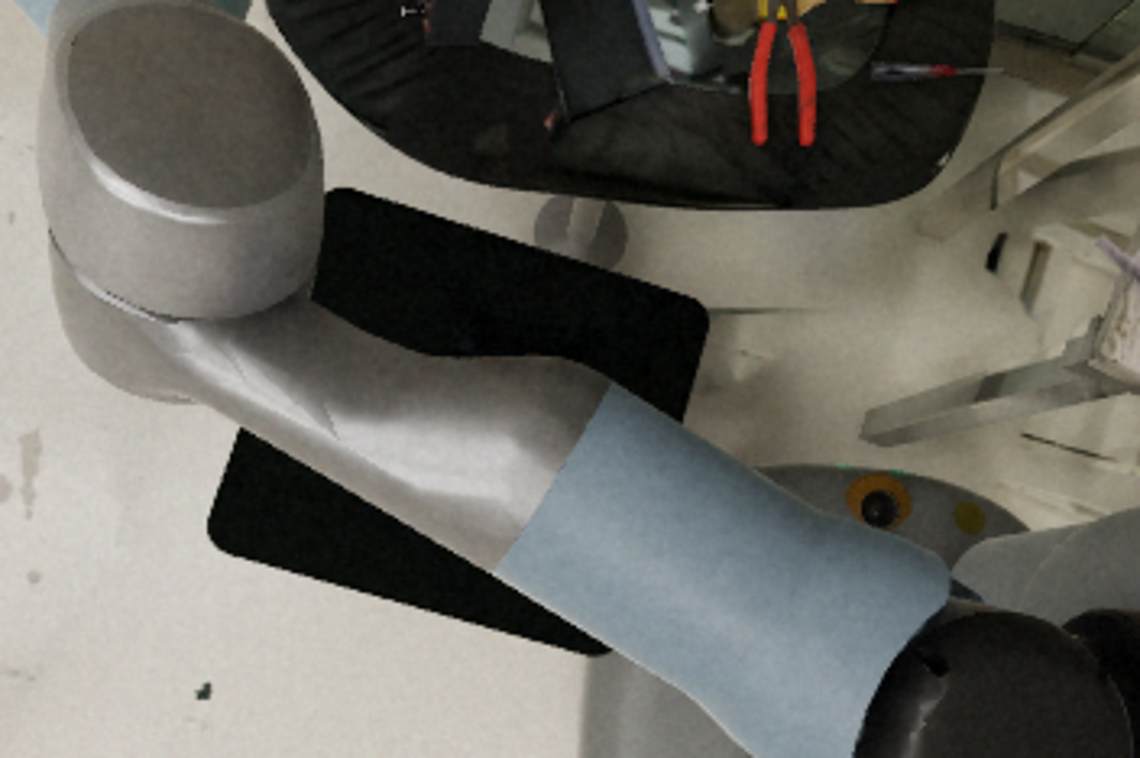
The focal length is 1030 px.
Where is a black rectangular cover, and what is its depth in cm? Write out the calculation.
Location: (610, 50)
Edge pixels: (547, 41), (650, 15)
Size in pixels = sqrt((650 - 547)^2 + (41 - 15)^2) = 106 px
True size ≈ 9.2 cm
Distance = focal length * true size / size in pixels = 1030 * 9.2 / 106 = 89.4 cm
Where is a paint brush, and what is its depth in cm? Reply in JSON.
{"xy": [749, 4], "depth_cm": 92.1}
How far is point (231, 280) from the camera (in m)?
0.34
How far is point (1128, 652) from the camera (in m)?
0.40
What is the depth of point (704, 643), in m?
0.36
